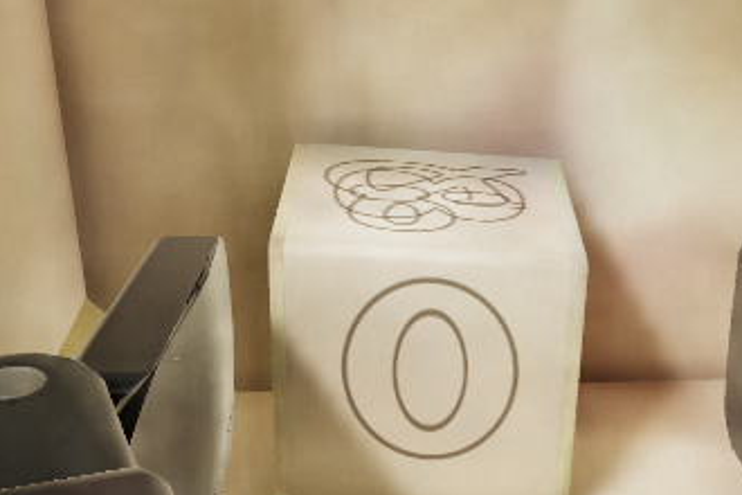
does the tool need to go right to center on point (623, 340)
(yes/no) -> Yes
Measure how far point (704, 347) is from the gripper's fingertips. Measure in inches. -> 1.5 in
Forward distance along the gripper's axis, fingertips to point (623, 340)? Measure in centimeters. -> 2.2 cm
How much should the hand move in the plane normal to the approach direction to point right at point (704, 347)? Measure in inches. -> Right: 1.2 in and down: 0.4 in
